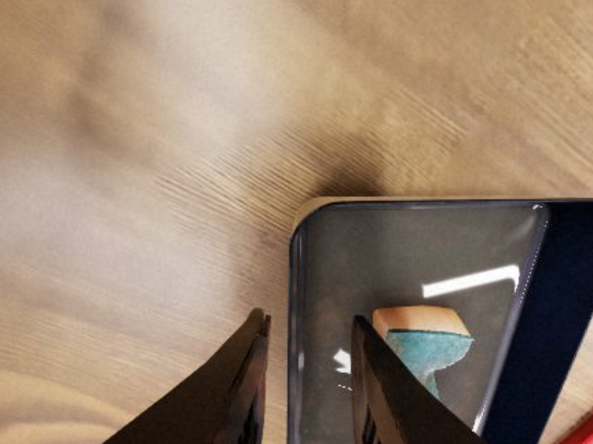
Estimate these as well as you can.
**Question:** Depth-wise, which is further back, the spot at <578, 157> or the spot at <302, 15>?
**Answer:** the spot at <578, 157>

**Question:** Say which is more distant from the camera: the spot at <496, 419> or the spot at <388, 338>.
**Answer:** the spot at <496, 419>

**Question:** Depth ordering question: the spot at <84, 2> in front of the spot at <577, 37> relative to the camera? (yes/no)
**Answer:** yes

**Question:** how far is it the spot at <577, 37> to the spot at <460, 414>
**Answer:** about 288 mm

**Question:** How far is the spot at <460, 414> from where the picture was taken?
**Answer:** about 230 mm

